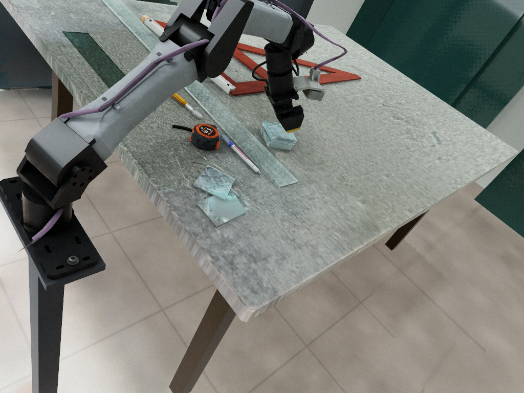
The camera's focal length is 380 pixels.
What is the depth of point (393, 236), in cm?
208.4
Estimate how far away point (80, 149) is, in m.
0.487
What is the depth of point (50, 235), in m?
0.544
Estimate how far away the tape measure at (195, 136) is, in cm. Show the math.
Real span ≈ 5.0 cm
Edges: (195, 124), (195, 146)
Apparent span = 146 - 124 = 22 px
Distance = focal length × real span / apparent span = 380 × 5.0 / 22 = 86.4 cm
